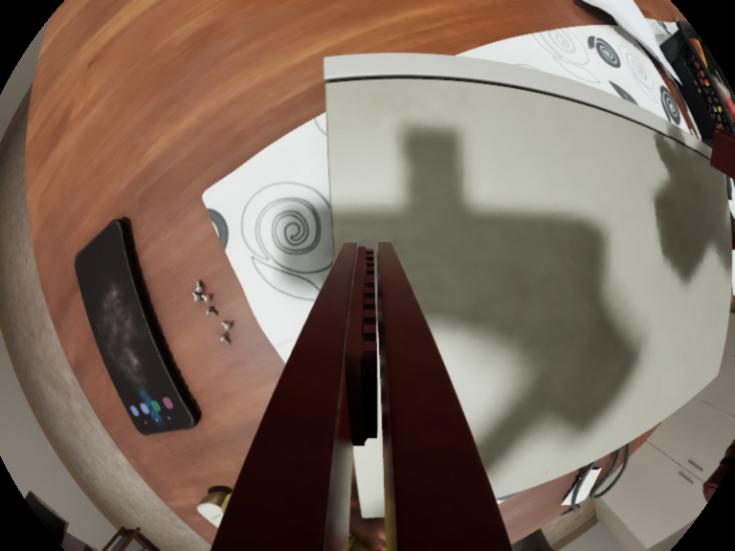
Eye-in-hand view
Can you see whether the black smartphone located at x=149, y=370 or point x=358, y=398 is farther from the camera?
the black smartphone located at x=149, y=370

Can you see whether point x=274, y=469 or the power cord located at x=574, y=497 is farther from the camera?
the power cord located at x=574, y=497

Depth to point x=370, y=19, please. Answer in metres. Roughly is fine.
0.15 metres

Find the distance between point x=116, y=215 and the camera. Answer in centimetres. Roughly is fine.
16 centimetres

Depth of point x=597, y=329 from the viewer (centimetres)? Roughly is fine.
12 centimetres

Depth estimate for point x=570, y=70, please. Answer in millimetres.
150 millimetres

